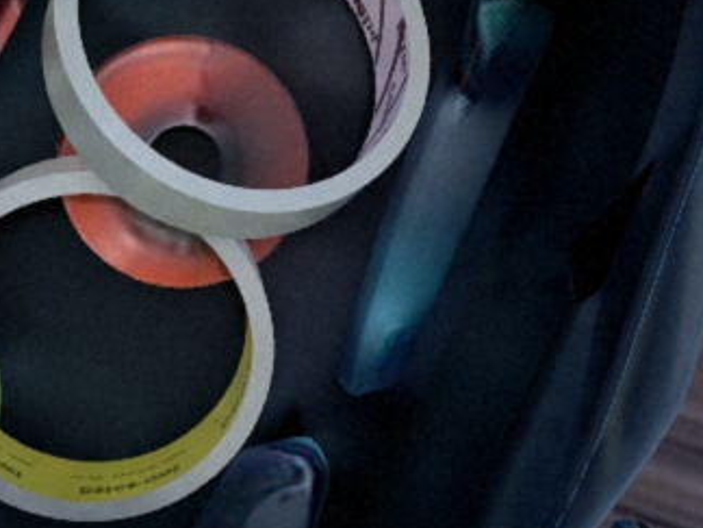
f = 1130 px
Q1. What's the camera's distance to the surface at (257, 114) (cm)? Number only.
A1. 30

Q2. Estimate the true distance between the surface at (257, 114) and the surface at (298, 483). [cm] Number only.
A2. 10

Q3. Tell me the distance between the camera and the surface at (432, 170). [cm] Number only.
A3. 31

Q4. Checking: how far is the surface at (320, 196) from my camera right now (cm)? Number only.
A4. 27

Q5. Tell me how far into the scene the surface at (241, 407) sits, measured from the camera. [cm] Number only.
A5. 30

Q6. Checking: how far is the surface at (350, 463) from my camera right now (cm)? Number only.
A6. 34

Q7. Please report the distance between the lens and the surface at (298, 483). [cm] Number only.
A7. 31

